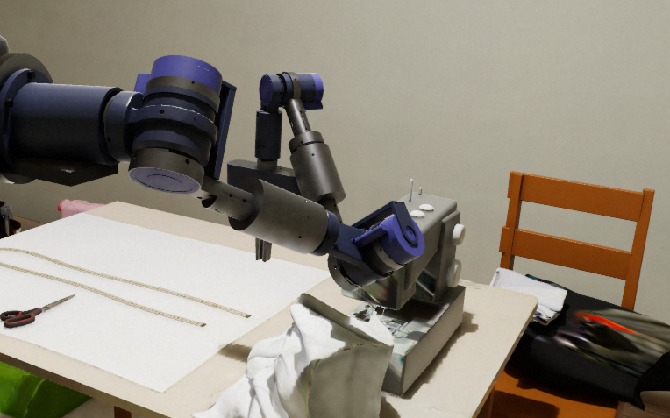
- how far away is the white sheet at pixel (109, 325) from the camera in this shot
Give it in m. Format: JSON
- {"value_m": 1.54}
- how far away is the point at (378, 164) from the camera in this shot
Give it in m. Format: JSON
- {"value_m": 3.27}
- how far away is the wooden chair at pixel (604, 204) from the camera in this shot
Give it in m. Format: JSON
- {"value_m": 2.17}
